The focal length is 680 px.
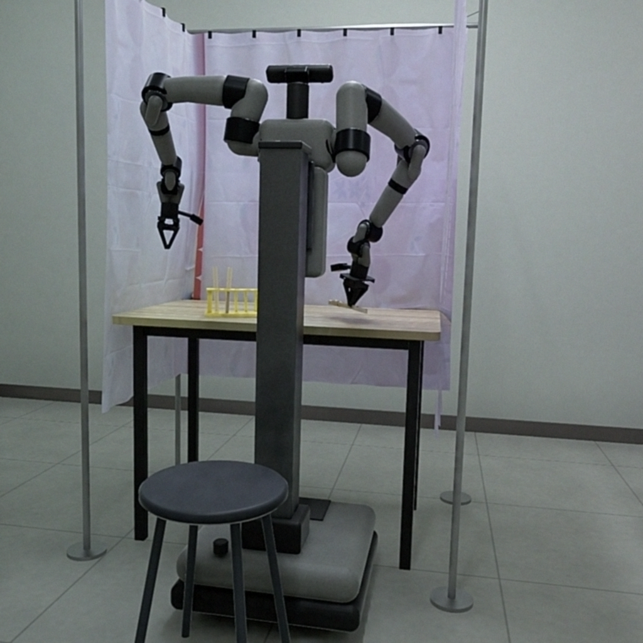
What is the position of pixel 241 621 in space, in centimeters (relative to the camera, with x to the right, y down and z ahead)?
(-16.1, 60.5, 136.7)

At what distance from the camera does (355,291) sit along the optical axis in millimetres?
2109

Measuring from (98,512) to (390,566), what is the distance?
1.069 metres

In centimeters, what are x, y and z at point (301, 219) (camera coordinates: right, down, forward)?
(-4.9, -25.1, 167.2)

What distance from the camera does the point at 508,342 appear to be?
3.504 meters

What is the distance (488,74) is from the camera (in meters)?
3.370

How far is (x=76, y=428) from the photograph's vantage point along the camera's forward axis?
3.448 metres

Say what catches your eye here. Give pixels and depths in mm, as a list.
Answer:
- yellow test tube rack (249, 313): 2157 mm

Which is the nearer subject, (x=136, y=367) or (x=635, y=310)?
(x=136, y=367)

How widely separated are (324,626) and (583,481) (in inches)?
64.79

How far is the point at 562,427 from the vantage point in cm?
349.4

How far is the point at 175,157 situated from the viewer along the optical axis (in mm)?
2052

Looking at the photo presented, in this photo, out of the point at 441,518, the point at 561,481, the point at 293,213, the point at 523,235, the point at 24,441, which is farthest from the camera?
the point at 523,235

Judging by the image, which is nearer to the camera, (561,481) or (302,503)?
(302,503)

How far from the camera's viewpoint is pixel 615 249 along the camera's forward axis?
3362 millimetres

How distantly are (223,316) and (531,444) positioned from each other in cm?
194.3

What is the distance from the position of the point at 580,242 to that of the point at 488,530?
167.4 centimetres

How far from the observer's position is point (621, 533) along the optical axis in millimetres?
2370
